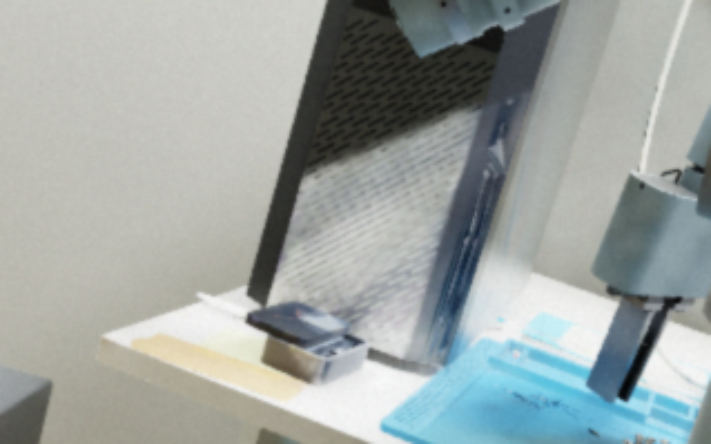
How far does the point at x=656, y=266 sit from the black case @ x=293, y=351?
11.2 in

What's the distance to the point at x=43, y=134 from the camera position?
65.7 in

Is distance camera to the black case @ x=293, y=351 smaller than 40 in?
Yep

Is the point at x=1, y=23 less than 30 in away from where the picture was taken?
Nope

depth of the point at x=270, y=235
36.0 in

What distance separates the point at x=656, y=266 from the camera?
29.3 in

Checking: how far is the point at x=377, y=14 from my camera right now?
33.5 in

